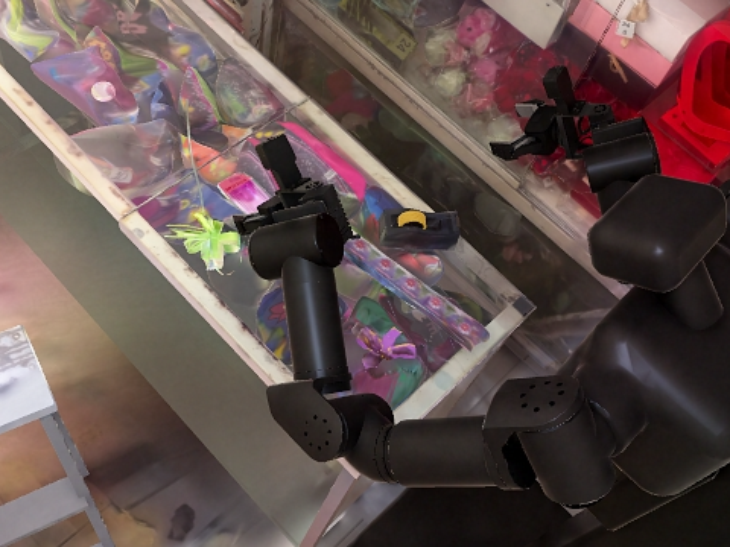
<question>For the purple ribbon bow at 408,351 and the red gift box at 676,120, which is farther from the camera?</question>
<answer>Looks like the red gift box.</answer>
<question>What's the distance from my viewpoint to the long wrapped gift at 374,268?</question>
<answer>I'd say 148 centimeters.</answer>
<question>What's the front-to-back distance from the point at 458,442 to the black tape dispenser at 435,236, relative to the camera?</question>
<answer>About 52 centimeters.</answer>
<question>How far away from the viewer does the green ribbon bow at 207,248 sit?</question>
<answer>It's 143 centimeters away.</answer>
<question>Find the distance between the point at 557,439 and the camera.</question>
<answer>That's 90 centimeters.</answer>
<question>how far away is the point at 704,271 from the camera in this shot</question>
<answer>Approximately 97 centimeters.</answer>
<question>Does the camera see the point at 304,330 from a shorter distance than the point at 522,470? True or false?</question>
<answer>false</answer>
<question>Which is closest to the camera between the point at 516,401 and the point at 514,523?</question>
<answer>The point at 516,401 is in front.</answer>
